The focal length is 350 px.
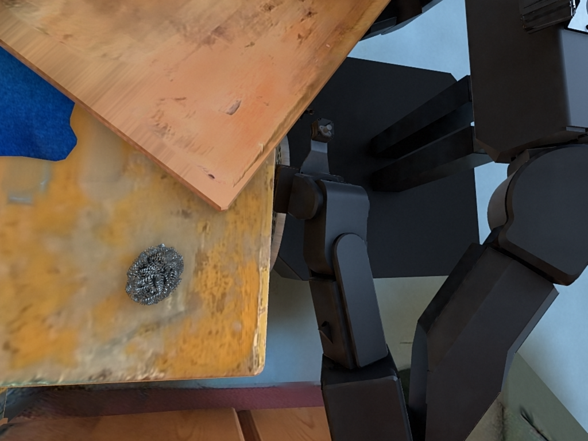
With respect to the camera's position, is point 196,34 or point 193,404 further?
point 193,404

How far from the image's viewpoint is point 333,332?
1.357 ft

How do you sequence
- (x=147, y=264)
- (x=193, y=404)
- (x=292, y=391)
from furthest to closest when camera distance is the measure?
(x=292, y=391)
(x=193, y=404)
(x=147, y=264)

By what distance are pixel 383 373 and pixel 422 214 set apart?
2.246 ft

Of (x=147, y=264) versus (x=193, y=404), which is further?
(x=193, y=404)

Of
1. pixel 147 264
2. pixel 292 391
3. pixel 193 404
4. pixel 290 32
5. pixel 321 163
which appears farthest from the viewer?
pixel 292 391

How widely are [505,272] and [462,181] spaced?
737 millimetres

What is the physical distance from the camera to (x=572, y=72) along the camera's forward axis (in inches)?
13.80

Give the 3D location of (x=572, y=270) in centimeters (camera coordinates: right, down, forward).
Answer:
(27.1, 4.9, 34.5)

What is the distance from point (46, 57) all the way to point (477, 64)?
1.581 feet

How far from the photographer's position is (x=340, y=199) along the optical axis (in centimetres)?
41.1

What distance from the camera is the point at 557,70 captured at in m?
0.35

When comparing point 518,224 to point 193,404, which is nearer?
point 518,224

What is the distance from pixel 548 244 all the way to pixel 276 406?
29.31 inches

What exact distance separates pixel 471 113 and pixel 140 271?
0.65 m

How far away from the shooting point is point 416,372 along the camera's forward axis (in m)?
0.44

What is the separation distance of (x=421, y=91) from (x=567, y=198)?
772 mm

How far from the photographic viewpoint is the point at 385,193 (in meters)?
0.96

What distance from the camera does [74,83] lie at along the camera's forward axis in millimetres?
340

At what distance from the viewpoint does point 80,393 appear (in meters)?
0.90

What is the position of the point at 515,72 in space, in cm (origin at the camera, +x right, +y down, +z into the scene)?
(24.8, -16.6, 39.5)

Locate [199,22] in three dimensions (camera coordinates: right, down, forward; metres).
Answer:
(-0.103, -0.215, 0.385)

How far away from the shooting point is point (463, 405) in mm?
382
